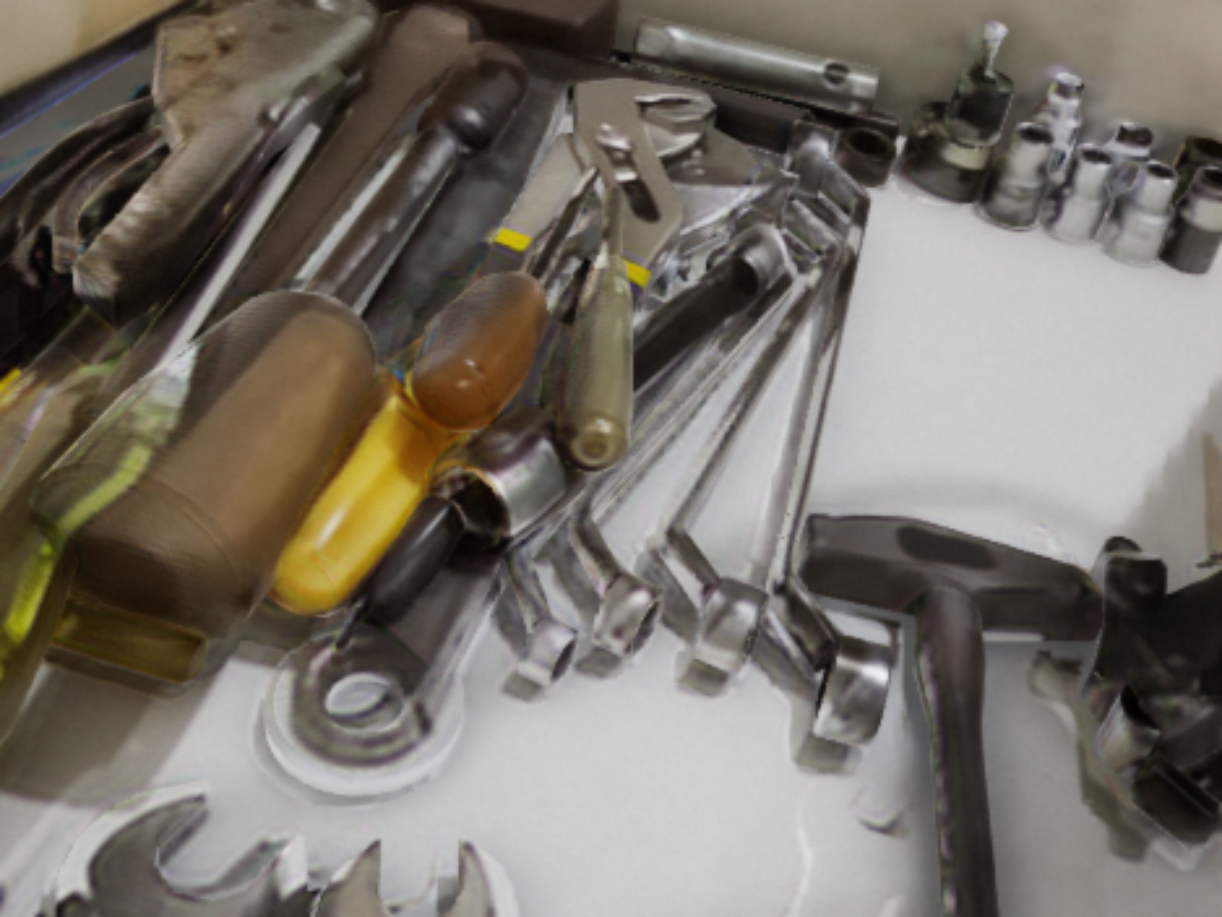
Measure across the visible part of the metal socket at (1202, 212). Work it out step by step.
Real size ≈ 4.3 cm
Edge pixels: (1185, 273), (1215, 167)
Size in pixels = √((1215 − 1185)² + (273 − 167)²) = 110 px
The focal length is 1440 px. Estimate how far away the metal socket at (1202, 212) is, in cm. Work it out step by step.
Depth = focal length × real size / size in pixels = 1440 × 4.3 / 110 = 56.3 cm
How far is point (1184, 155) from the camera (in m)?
0.577
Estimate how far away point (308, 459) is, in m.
0.341
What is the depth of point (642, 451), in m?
0.402
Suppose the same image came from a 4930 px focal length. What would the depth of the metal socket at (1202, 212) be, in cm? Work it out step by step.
Depth = focal length × real size / size in pixels = 4930 × 4.3 / 110 = 192.7 cm
